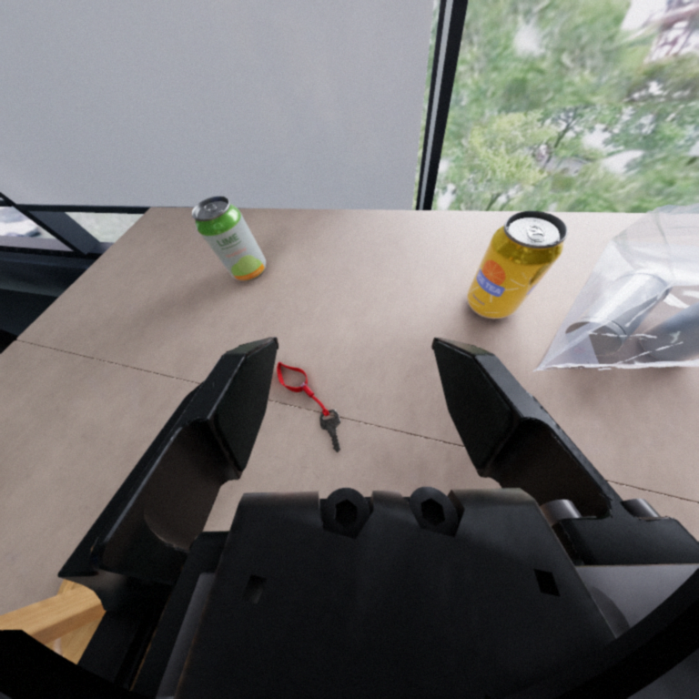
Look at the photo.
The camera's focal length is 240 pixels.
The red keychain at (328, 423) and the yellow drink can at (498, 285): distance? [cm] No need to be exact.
25 centimetres
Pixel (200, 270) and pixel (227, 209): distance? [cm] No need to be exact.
17 centimetres
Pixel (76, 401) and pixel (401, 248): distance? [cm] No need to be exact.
55 centimetres
